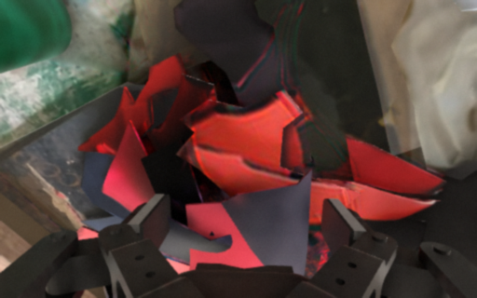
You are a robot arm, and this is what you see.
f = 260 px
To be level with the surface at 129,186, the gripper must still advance 1 in.
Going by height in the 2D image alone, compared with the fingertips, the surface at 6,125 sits higher.
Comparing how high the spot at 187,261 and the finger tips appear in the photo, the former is lower.
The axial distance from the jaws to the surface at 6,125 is 2 in.
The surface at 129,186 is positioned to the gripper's left.
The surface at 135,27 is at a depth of 7 in.
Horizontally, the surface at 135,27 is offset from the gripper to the left.
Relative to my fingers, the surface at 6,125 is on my left.
